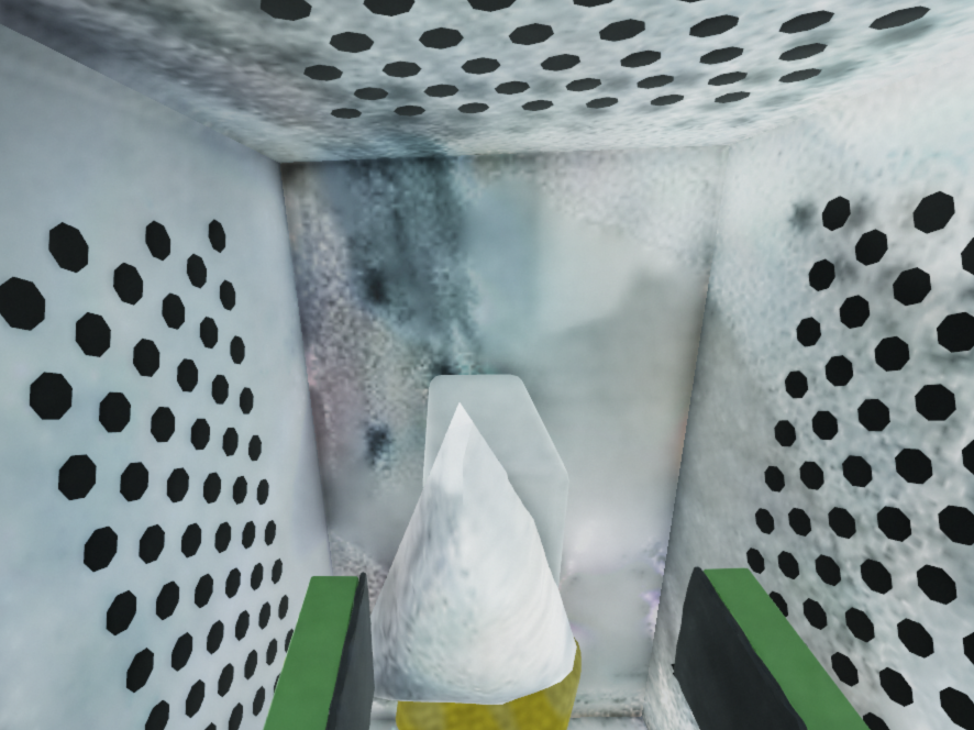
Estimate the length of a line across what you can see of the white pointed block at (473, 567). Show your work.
Real size ≈ 8.4 cm
Edge pixels: (473, 375), (473, 703)
Size in pixels = 703 − 375 = 328 px
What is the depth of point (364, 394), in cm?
16.6
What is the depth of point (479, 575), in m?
0.086
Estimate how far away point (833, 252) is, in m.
0.109
